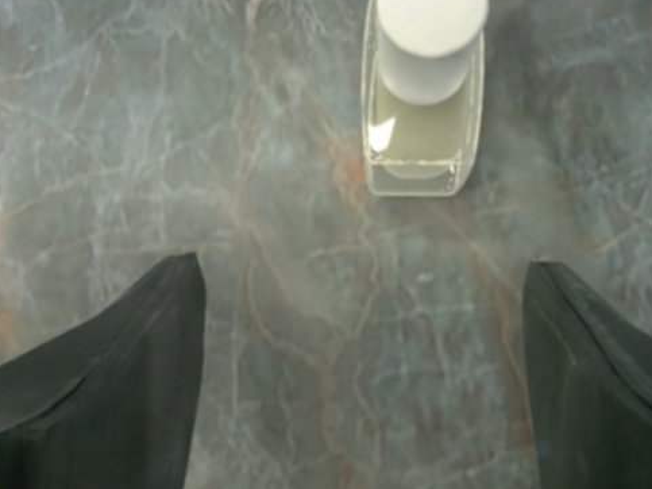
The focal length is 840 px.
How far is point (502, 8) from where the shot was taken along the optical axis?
0.591 ft

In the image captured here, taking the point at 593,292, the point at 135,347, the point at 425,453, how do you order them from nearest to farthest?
the point at 135,347, the point at 593,292, the point at 425,453

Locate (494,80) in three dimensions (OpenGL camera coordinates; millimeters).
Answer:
(36, 35, -178)

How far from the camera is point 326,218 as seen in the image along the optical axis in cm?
17.7

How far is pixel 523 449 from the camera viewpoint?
0.167 meters

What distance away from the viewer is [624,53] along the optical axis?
0.579 ft

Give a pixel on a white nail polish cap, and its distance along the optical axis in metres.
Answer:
(427, 56), 0.114 metres

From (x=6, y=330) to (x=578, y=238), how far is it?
0.399 feet

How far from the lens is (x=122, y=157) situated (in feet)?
0.599

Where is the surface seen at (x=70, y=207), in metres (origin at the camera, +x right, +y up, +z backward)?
(-0.055, 0.008, -0.182)

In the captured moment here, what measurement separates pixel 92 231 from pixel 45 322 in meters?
0.021

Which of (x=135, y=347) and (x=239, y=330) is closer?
(x=135, y=347)

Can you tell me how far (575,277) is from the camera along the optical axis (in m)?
0.133

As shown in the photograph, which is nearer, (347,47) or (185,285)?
(185,285)

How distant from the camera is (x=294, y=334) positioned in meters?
0.174

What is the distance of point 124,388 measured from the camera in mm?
99

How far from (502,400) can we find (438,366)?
15 millimetres

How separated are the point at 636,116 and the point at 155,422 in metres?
0.119
